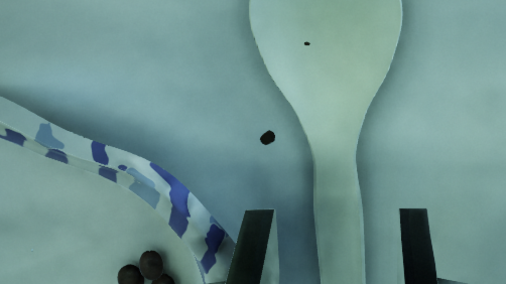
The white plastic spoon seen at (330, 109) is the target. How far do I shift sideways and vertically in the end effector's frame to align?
Left by 0.2cm, up by 2.3cm
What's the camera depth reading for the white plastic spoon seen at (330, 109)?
~20.0cm
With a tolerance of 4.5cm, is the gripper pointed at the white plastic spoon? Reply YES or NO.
YES
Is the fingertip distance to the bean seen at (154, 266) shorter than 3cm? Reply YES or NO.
NO
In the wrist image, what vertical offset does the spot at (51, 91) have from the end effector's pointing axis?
Up by 2.5cm
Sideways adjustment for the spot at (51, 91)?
Left by 7.7cm
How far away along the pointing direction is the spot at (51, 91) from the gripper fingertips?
~3.6cm
